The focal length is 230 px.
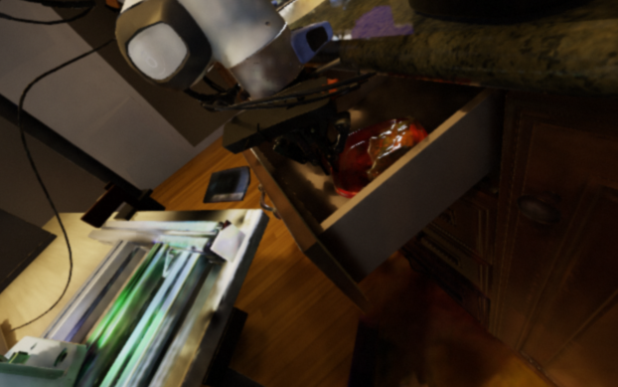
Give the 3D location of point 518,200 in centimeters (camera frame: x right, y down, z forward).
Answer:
(18.8, 0.4, 22.2)

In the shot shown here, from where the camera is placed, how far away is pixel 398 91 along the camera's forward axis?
0.478m

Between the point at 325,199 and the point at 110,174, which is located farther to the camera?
the point at 110,174

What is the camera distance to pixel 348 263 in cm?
26.0

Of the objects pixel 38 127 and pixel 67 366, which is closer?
pixel 67 366

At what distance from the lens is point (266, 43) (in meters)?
0.227

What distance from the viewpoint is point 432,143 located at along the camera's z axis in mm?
223

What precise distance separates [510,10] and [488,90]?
0.340 ft

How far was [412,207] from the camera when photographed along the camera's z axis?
26.3cm

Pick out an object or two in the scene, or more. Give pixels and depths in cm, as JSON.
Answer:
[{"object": "wooden cabinet", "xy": [467, 260], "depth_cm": 46.1}]

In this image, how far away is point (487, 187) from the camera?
1.483ft

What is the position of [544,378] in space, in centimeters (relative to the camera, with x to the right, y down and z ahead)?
(51.2, 39.6, 56.9)

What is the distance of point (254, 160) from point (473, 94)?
0.367 meters

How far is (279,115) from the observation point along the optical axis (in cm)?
22.6

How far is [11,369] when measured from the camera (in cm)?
18.9

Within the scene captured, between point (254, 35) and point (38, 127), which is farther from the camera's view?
point (38, 127)

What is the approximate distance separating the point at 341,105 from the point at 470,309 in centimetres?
64.2

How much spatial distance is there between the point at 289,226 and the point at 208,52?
0.654ft
